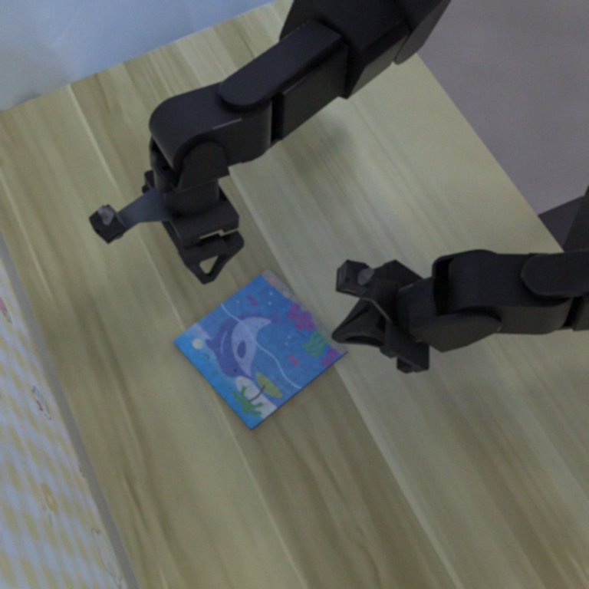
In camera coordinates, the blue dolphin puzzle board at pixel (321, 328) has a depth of 104.3 centimeters.
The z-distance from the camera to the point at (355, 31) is 89.8 centimeters.
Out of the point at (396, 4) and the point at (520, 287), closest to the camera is the point at (520, 287).
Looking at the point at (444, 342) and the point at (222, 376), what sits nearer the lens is the point at (444, 342).
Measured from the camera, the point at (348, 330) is 91.9 centimeters away.
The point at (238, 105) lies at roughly 82.5 centimeters from the camera.
